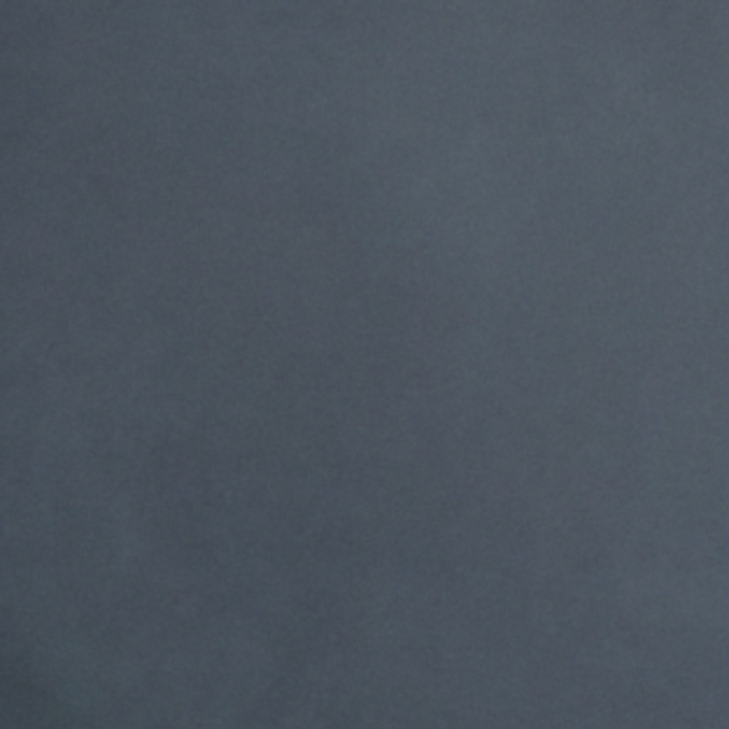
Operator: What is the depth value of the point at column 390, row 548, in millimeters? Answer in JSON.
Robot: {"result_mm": 89}
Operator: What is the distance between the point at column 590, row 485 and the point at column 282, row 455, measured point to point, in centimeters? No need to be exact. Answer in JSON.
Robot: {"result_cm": 2}
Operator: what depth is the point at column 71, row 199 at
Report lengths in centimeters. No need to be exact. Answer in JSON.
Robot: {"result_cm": 9}
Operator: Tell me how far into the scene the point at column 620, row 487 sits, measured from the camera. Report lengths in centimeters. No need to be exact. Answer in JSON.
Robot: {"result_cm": 9}
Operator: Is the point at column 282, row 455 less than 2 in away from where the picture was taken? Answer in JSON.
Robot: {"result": false}
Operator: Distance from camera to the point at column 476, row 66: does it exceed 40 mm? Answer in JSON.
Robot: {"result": true}
